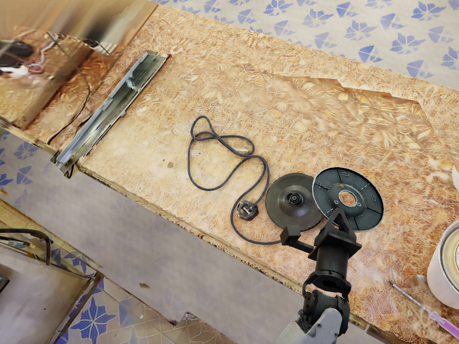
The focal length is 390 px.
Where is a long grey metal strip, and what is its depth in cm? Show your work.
Position in the image: (77, 148)
Endpoints: (59, 168), (157, 55)
Span in the image = sqrt((157 - 59)^2 + (168 - 55)^2) = 150 px
Physical span ≈ 48.2 cm
Depth = focal length * physical span / span in the image = 390 * 48.2 / 150 = 125.3 cm
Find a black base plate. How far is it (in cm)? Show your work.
Position in the image: (356, 214)
Endpoints: (312, 181), (383, 215)
Span in the image = sqrt((383 - 312)^2 + (215 - 181)^2) = 79 px
Physical span ≈ 16.5 cm
Depth = focal length * physical span / span in the image = 390 * 16.5 / 79 = 81.5 cm
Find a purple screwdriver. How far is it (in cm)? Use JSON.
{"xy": [455, 332], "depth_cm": 78.8}
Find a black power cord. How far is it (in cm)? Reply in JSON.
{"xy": [245, 212], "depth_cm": 99.2}
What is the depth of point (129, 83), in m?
1.27
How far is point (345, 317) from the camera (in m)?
0.64
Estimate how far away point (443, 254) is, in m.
0.69
